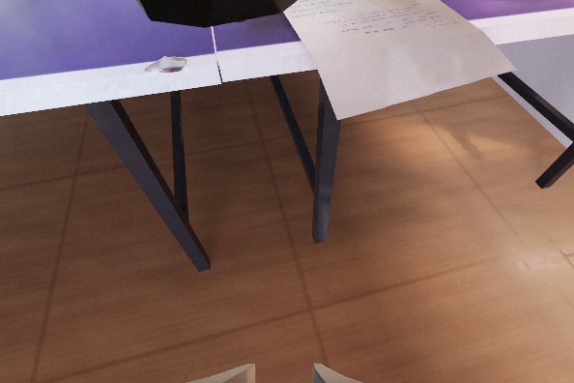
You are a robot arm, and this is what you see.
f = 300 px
Relative to the gripper, the spot at (468, 73) is on the right.
For the fingers to line up with the spot at (425, 60), the hand should shift 5.8 in to the right.
Measured in the wrist cam image, the spot at (462, 53)'s vertical distance from the end effector's aim line is 9.5 in up.
The remaining forward travel before the fingers are even with the spot at (468, 73) is 8.9 in.
